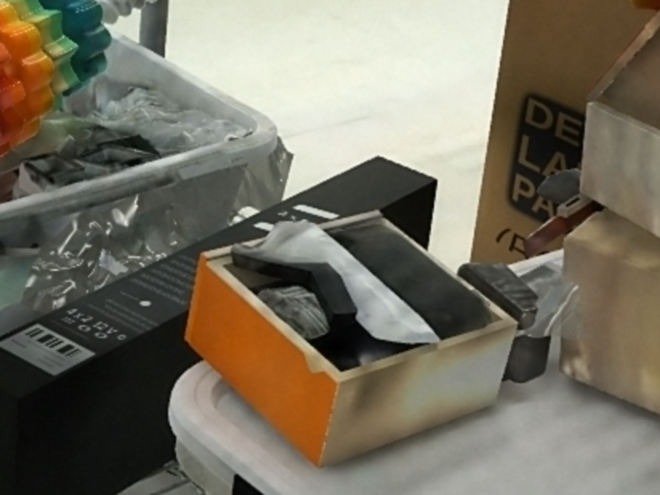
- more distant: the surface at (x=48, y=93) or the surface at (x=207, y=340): the surface at (x=48, y=93)
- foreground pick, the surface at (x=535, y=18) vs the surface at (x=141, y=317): the surface at (x=141, y=317)
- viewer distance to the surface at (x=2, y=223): 117.8 centimetres
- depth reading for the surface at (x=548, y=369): 100.9 centimetres
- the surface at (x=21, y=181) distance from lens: 123.3 centimetres
